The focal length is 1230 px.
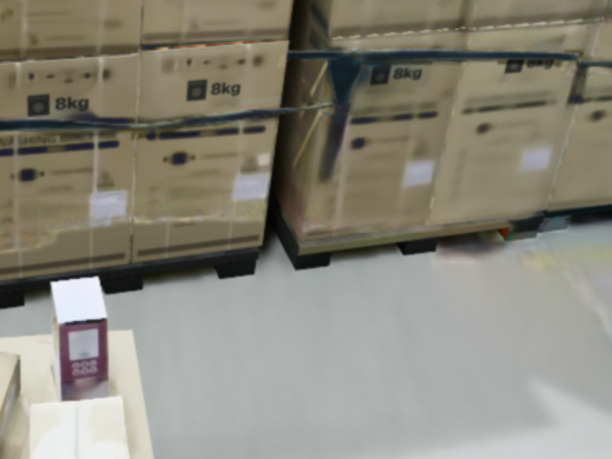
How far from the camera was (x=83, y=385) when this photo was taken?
3286 millimetres

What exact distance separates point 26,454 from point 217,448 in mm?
1346

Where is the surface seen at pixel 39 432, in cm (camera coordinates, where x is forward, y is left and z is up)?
(302.0, 66.0, -50.4)

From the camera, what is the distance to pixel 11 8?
4072 millimetres

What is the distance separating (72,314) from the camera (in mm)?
3150

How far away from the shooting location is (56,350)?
3288mm

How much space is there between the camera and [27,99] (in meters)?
4.305

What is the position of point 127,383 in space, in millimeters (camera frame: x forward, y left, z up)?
(3404, 497, -430)

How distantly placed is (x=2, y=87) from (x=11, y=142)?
0.241 meters

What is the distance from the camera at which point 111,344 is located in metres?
3.517

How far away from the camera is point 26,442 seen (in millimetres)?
3194

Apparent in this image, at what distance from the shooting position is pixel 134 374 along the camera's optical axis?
3.436 m

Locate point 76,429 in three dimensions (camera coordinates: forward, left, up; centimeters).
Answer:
(303.8, 57.2, -50.0)

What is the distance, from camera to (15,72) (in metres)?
4.220

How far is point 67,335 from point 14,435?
1.024 ft
